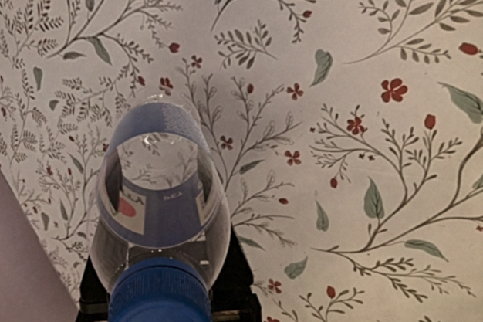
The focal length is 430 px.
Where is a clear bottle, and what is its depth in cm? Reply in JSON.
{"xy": [141, 200], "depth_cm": 14.9}
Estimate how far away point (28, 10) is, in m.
0.502
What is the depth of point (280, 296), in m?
0.392
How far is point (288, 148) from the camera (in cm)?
34.1
